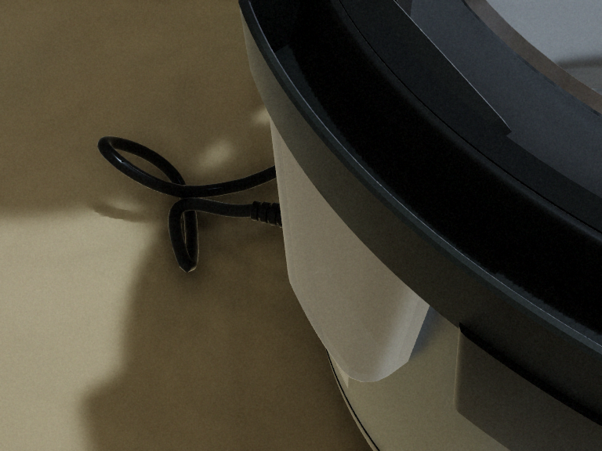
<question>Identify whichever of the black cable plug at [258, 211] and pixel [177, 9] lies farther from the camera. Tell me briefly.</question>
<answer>My answer is pixel [177, 9].</answer>
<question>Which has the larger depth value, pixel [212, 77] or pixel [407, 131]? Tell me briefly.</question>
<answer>It would be pixel [212, 77].</answer>
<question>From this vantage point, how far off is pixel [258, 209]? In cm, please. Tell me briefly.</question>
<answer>Estimated at 37 centimetres.</answer>
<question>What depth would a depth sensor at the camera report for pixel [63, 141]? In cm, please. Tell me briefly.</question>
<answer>Pixel [63, 141] sits about 45 centimetres away.</answer>
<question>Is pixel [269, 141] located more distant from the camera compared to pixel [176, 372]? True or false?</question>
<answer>true</answer>
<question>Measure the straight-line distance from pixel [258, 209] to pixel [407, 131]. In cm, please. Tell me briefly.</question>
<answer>The distance is about 23 centimetres.</answer>
